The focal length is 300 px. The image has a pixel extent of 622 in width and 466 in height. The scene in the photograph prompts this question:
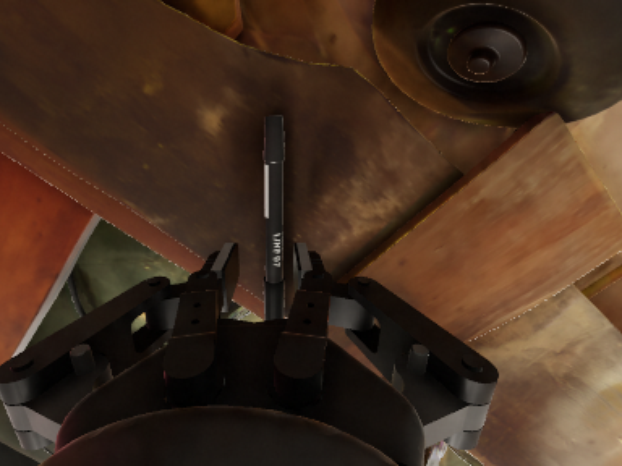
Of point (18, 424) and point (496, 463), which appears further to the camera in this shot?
point (496, 463)

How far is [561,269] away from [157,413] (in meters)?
0.219

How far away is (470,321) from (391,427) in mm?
154

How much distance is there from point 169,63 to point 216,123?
1.39 inches

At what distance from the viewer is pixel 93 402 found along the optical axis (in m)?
0.066

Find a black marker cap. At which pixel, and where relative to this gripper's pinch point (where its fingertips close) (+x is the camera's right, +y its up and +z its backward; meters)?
(272, 292), offset (0.002, -0.019, -0.015)

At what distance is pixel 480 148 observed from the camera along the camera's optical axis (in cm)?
21.1

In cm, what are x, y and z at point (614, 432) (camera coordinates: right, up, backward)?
(23.6, -15.8, -26.2)

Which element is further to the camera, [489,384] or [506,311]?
[506,311]

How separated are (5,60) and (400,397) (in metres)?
0.228

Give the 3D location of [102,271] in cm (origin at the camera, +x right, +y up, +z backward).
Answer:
(-20.3, -3.7, -27.0)

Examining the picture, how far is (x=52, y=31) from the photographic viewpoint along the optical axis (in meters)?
0.135

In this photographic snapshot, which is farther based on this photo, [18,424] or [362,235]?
[362,235]

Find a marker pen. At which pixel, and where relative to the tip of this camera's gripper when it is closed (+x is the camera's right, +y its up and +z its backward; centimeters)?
[276,261], offset (0.5, 0.0, -0.9)

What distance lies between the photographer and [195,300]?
97 millimetres

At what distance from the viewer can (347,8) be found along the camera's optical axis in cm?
17.6

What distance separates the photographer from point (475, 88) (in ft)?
0.551

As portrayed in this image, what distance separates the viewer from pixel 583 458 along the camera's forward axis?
0.894 feet

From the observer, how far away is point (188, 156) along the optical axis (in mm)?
160
